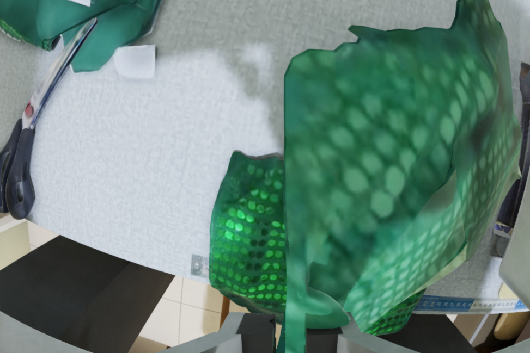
hand-cam up/down offset from the tool axis to the black handled scissors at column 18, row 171: 0.066 m up.
the small white scrap vertical alignment error from the gripper axis, hand camera: 0.152 m up.
the black handled scissors horizontal side vs hand: Left.
the black handled scissors forward distance from tips along the approach axis: 0.088 m.
lateral move to align with the small white scrap: 0.116 m left.
forward reach from fingertips to the small white scrap: 0.086 m.
